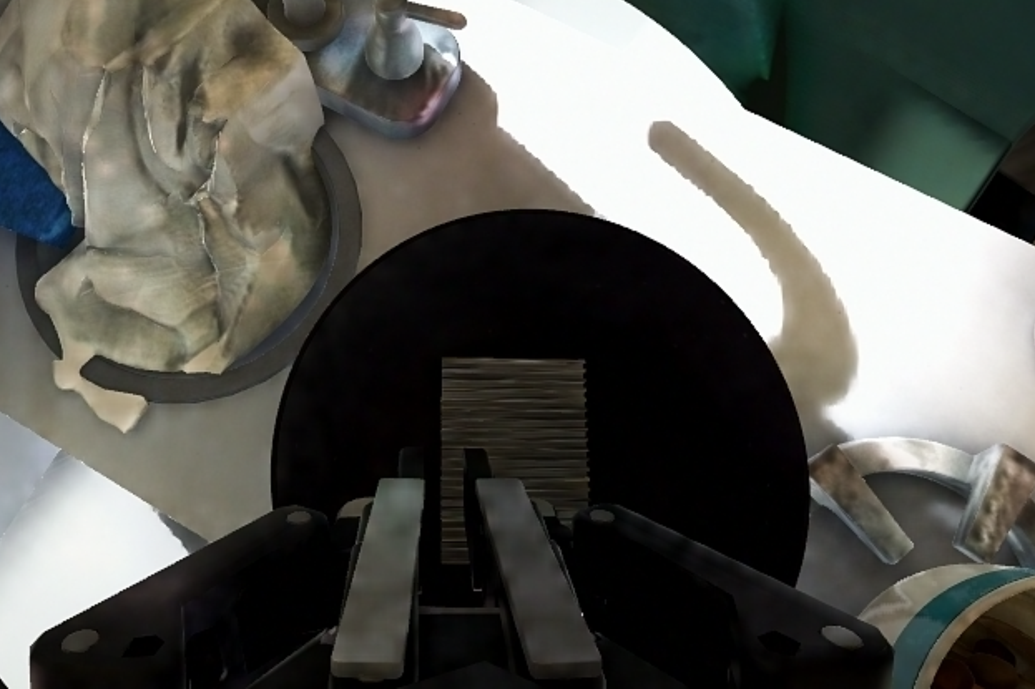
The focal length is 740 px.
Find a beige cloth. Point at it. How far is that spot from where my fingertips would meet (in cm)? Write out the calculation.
Where the fingertips would meet: pixel (443, 482), depth ≈ 20.2 cm
Beige cloth: pixel (112, 118), depth ≈ 29.6 cm
Forward = object depth - fingertip depth = 29.6 - 20.2 = 9.4 cm
Right of the fingertips ≈ -13.0 cm
Down from the fingertips ≈ -12.1 cm
Straight-line distance = sqrt(forward^2 + right^2 + down^2) = sqrt(9.4^2 + (-13.0)^2 + (-12.1)^2) = 20.1 cm
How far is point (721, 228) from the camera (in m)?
0.351
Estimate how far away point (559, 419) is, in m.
0.289
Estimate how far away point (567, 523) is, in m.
0.285
